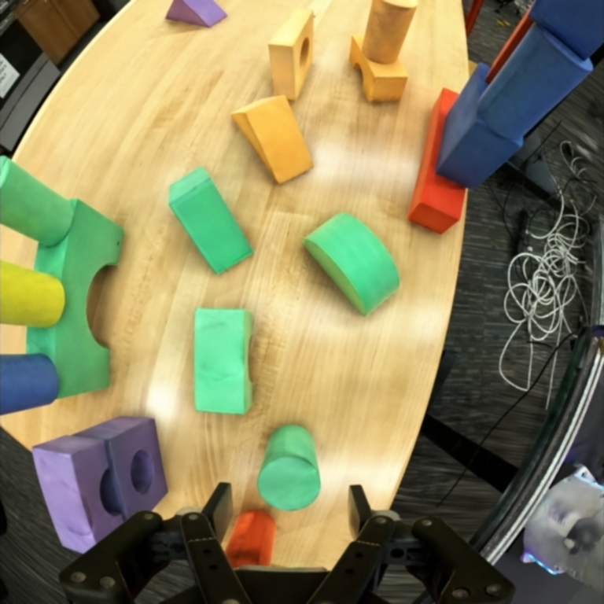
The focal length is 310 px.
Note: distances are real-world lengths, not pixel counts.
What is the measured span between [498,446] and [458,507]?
349 millimetres

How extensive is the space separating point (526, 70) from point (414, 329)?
208 millimetres

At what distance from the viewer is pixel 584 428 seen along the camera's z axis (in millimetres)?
327

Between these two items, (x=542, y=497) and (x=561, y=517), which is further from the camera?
(x=542, y=497)

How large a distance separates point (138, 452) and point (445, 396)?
4.083 ft

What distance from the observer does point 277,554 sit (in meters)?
0.222

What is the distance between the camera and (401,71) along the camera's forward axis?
0.235 metres

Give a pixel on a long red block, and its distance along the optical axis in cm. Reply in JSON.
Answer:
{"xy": [433, 207], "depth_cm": 21.9}

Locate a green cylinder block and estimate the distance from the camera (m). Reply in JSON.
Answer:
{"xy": [280, 478], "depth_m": 0.162}

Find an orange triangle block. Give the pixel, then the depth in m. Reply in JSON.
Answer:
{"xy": [261, 127], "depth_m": 0.226}

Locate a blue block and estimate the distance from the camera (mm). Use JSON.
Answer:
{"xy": [520, 104], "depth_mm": 116}

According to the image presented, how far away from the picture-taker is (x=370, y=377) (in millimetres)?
242

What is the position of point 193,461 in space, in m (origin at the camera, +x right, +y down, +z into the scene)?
(-0.094, 0.139, 0.234)

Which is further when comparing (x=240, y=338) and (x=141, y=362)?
(x=141, y=362)

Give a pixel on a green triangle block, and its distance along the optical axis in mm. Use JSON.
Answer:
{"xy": [207, 229], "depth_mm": 226}

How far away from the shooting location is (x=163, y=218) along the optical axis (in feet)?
0.848

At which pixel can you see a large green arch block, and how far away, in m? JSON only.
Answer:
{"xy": [85, 362], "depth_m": 0.205}

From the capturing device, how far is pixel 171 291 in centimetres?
25.1

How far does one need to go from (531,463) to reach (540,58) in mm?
506

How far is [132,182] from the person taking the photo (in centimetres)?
26.4

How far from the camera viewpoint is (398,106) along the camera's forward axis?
0.896ft

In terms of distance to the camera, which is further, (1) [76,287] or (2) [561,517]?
(2) [561,517]

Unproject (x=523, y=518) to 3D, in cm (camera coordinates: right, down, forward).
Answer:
(32.9, 32.2, 29.4)
